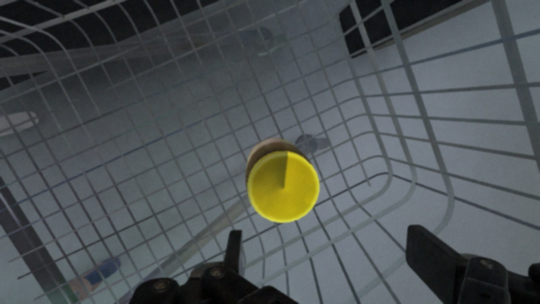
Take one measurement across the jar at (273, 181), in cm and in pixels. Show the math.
Real size ≈ 6.1 cm
Edge pixels: (247, 191), (313, 168)
Size in the image = sqrt((313 - 247)^2 + (191 - 168)^2) = 70 px
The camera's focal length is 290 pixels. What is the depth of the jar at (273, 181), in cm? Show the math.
Depth = focal length * real size / size in the image = 290 * 6.1 / 70 = 25.3 cm
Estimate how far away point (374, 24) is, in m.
0.600
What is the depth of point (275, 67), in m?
0.345
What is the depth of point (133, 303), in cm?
8.9
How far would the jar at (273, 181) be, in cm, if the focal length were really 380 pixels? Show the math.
Depth = focal length * real size / size in the image = 380 * 6.1 / 70 = 33.1 cm
